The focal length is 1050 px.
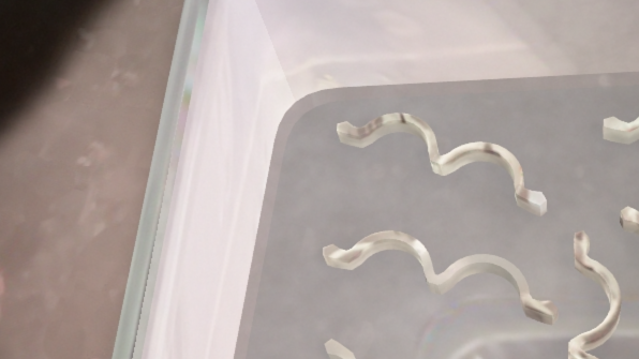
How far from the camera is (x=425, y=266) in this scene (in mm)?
332

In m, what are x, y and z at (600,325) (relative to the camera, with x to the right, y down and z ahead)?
(0.084, 0.043, 0.311)

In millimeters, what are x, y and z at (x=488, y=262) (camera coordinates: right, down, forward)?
(53, 26, 329)

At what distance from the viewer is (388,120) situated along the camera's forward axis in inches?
14.28

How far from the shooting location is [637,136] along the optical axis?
1.137ft

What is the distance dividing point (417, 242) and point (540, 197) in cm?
4.2

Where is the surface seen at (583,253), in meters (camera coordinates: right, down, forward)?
(0.082, 0.023, 0.324)

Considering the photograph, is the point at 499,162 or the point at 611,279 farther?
the point at 499,162

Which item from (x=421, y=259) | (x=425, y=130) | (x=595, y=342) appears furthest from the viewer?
(x=425, y=130)

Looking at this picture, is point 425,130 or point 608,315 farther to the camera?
point 425,130

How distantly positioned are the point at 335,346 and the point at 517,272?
0.061 meters

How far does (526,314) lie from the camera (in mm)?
324

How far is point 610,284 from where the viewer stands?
1.040 feet

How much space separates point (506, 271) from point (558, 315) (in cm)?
2.1

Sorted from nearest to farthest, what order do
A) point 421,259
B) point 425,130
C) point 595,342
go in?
point 595,342
point 421,259
point 425,130

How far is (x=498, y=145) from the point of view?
349mm

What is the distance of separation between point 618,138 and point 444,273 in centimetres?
7.6

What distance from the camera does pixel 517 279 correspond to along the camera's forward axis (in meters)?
0.324

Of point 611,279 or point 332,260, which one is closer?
point 611,279

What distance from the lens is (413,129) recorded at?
0.364 meters

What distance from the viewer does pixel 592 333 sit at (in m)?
0.310
